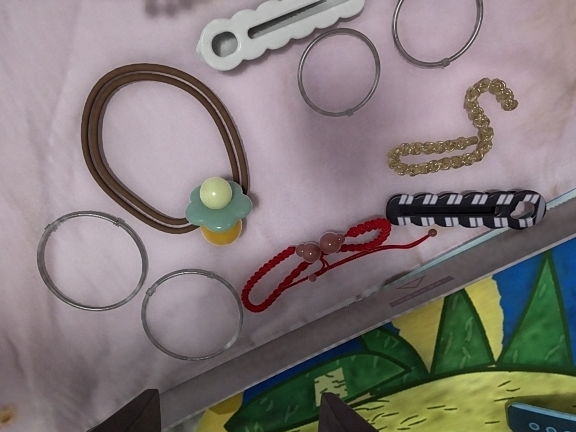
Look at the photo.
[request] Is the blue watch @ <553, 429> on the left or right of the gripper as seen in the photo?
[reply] right
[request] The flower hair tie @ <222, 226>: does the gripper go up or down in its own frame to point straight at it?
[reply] up
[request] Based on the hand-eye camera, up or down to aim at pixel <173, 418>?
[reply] down
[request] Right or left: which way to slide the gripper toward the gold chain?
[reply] right
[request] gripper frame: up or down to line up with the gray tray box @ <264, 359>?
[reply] down
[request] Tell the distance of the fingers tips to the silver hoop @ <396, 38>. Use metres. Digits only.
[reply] 0.139
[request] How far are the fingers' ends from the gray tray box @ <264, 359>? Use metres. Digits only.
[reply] 0.078
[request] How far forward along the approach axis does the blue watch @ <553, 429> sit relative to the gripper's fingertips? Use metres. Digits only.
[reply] 0.068
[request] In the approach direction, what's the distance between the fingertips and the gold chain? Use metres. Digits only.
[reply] 0.089
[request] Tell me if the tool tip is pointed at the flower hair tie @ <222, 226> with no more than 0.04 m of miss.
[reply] yep
